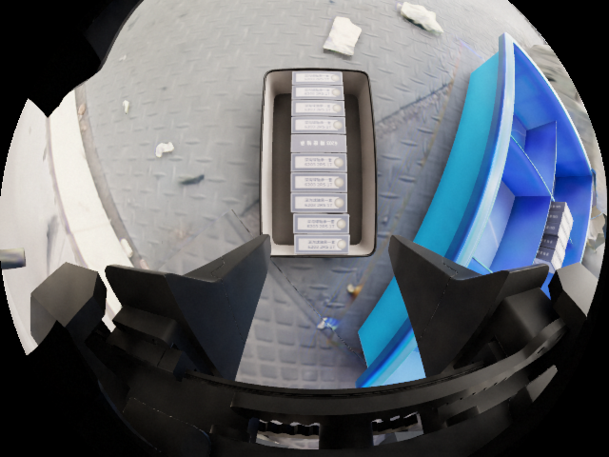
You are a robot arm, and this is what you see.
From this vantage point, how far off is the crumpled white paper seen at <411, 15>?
168 mm

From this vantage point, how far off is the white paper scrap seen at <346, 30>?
183 mm

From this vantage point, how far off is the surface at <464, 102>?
192 mm

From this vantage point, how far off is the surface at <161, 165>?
213 mm

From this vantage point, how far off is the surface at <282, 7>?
183 mm

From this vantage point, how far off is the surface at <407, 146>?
204 mm

